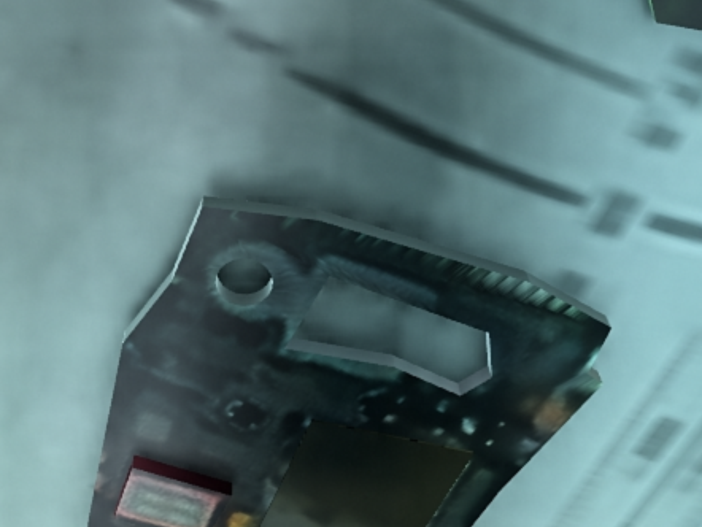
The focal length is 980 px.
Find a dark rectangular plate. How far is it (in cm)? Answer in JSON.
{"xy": [385, 470], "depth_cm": 12.8}
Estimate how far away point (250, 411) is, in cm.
12.3
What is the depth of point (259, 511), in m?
0.134
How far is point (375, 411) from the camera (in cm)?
12.3
